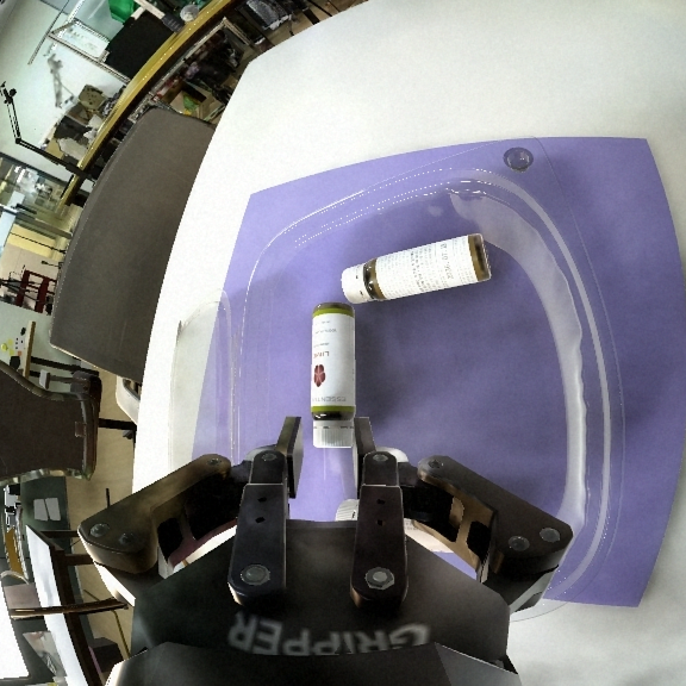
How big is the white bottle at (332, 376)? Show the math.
Actual size ≈ 6.4 cm
Endpoints: (332, 301), (332, 420)
Size in the image = 420 - 301 = 119 px
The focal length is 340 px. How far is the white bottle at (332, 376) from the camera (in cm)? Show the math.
Distance = focal length · actual size / size in the image = 340 · 6.4 / 119 = 18.3 cm
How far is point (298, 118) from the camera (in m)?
0.298
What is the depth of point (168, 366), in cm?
31.5
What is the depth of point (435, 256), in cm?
15.5
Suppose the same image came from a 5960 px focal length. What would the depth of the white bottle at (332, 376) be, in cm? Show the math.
Distance = focal length · actual size / size in the image = 5960 · 6.4 / 119 = 320.5 cm
